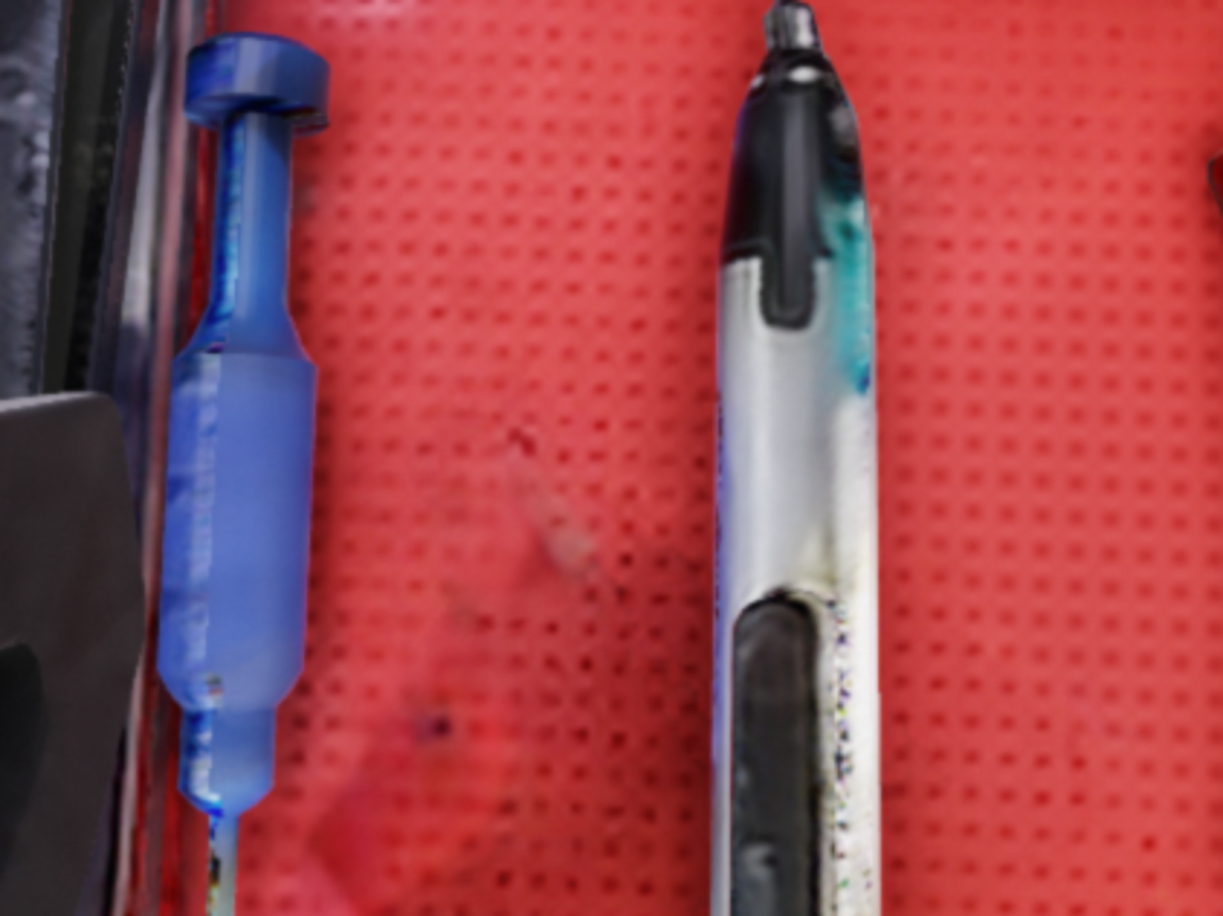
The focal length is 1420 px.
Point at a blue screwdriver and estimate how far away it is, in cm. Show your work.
Position in the image: (262, 392)
Opposite edges: (162, 573), (306, 580)
Size in pixels = √((306 − 162)² + (580 − 573)²) = 144 px
Physical size ≈ 1.5 cm
Distance from the camera = focal length × physical size ÷ size in pixels = 1420 × 1.5 ÷ 144 = 14.8 cm
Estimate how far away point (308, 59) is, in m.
0.16
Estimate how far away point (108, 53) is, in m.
0.15
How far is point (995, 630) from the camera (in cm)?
16.3
